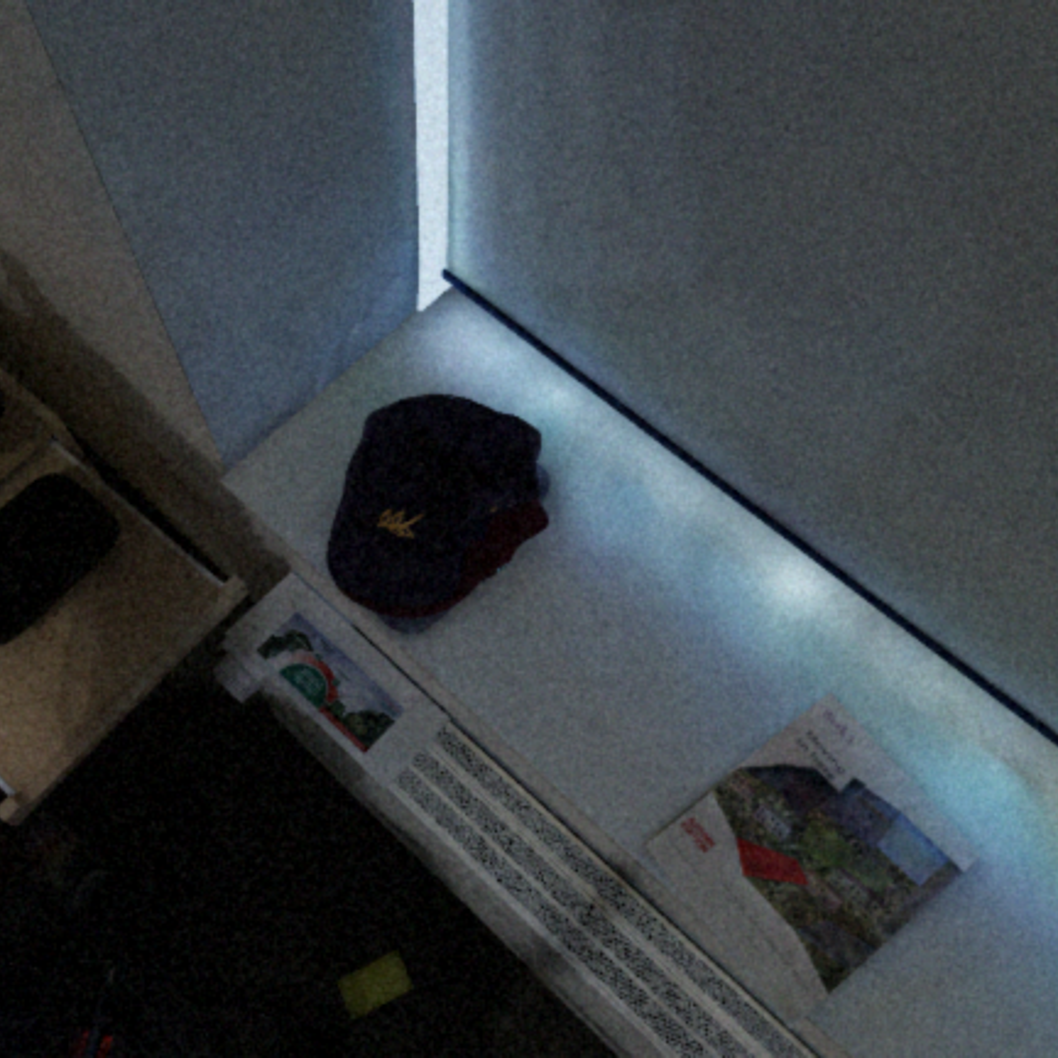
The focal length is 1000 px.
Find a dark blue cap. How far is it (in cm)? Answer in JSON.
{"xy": [417, 461], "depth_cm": 109.6}
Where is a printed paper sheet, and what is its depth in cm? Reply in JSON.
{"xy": [743, 851], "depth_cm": 104.7}
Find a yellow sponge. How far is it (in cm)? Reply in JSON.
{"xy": [380, 985], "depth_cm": 168.6}
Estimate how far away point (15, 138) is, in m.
0.901
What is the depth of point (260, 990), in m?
1.706
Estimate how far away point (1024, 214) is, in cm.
69.0
